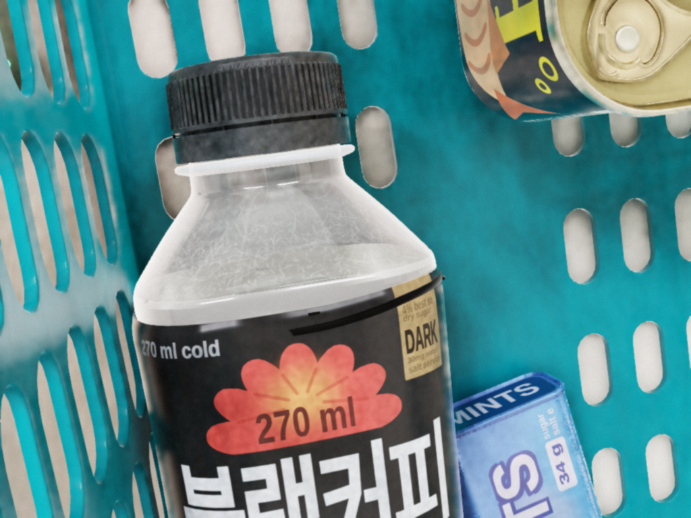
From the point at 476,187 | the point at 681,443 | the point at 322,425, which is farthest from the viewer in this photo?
the point at 681,443

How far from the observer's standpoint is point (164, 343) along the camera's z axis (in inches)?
6.00

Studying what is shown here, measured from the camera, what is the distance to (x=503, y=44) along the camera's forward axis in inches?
6.04

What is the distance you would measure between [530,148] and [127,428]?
13.4 cm

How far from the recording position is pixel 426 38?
21.9 centimetres

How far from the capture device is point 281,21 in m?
0.213

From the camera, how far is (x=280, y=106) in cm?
15.9

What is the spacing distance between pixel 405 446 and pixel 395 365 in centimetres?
1.7

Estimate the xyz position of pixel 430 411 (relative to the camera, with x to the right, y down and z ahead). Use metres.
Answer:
(0.017, 0.031, 0.163)

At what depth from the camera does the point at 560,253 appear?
233 millimetres

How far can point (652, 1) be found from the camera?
13.6 cm

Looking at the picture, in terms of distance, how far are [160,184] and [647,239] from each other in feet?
0.470

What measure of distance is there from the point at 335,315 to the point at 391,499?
3.9 cm

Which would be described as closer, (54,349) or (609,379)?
(54,349)

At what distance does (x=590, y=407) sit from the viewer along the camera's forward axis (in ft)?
0.789

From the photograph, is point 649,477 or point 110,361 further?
point 649,477

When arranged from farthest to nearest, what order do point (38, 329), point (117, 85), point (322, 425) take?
point (117, 85)
point (322, 425)
point (38, 329)

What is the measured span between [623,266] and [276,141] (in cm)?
12.7

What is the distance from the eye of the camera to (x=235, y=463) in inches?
6.01

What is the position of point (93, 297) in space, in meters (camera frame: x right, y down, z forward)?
(-0.048, 0.007, 0.155)

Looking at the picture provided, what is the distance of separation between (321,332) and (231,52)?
0.094m

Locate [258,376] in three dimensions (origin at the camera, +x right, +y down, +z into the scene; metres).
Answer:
(-0.016, 0.022, 0.151)
